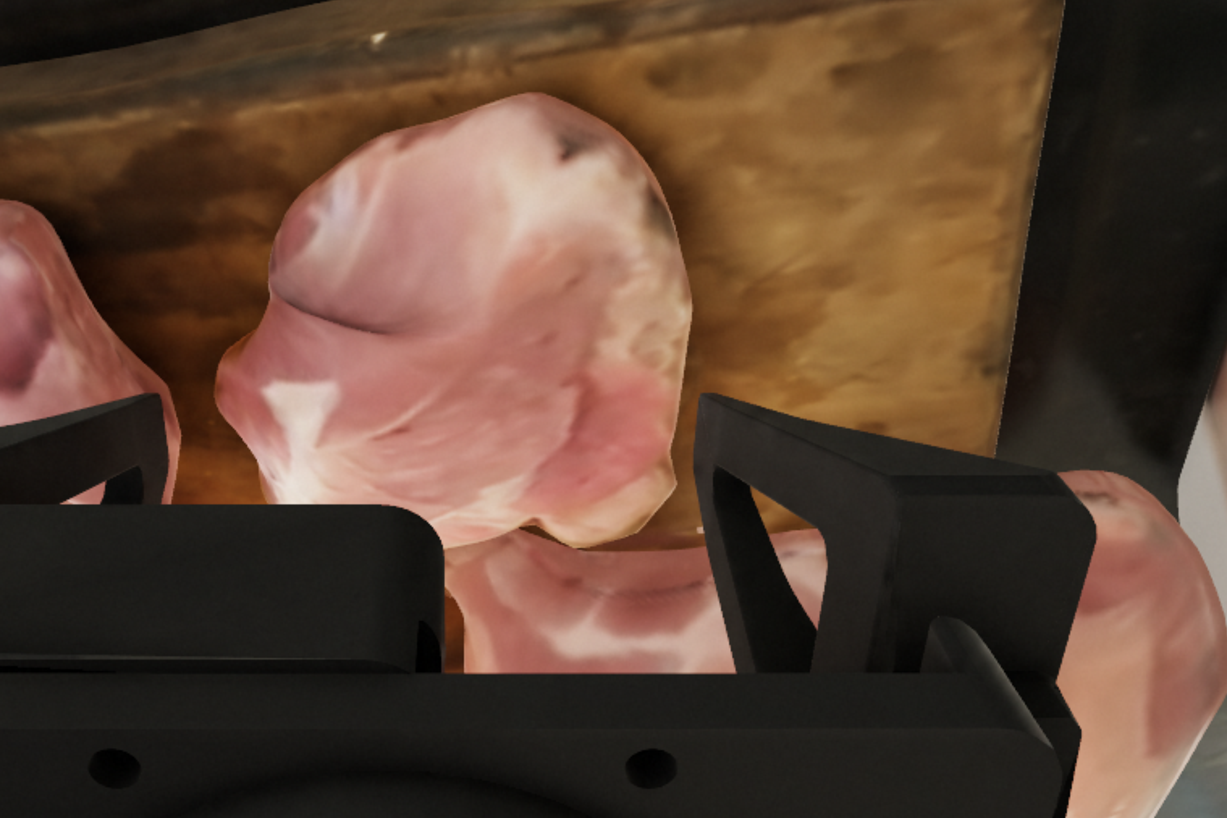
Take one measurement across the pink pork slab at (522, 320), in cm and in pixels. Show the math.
Actual size ≈ 8.8 cm
Endpoints: (261, 320), (691, 320)
Apparent size = 691 - 261 = 430 px
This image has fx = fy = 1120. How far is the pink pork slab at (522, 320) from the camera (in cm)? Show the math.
Depth = focal length · actual size / apparent size = 1120 · 8.8 / 430 = 22.9 cm
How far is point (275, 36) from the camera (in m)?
0.226
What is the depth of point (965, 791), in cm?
8.4
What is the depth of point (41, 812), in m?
0.085
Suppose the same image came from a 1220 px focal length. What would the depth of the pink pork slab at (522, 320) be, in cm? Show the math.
Depth = focal length · actual size / apparent size = 1220 · 8.8 / 430 = 25.0 cm
